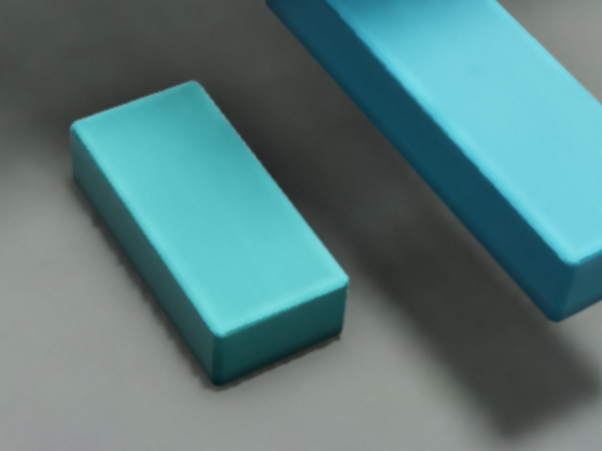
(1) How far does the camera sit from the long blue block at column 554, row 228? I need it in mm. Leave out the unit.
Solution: 250
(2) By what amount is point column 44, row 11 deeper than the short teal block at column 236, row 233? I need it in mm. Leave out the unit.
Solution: 57
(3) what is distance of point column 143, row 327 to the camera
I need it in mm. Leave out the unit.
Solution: 297
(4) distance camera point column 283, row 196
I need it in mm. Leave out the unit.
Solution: 298
